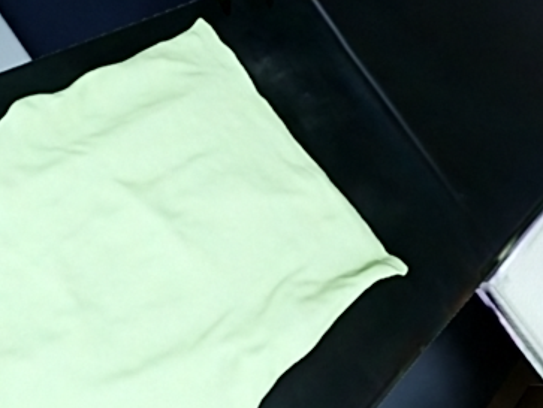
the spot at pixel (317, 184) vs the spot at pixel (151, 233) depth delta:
13.0 centimetres
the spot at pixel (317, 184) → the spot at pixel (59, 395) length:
40.8 centimetres
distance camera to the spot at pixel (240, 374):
51.7 centimetres
